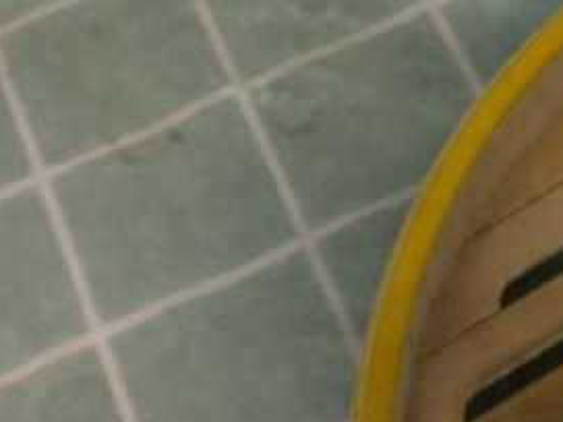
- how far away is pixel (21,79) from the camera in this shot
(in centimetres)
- around 30.3 centimetres
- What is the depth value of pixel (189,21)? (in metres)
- around 0.302 metres
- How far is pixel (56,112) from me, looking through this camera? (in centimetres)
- around 29.9 centimetres
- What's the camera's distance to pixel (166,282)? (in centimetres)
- around 28.2 centimetres
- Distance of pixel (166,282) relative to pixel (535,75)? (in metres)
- around 0.101 metres
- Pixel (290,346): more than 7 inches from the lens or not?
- yes
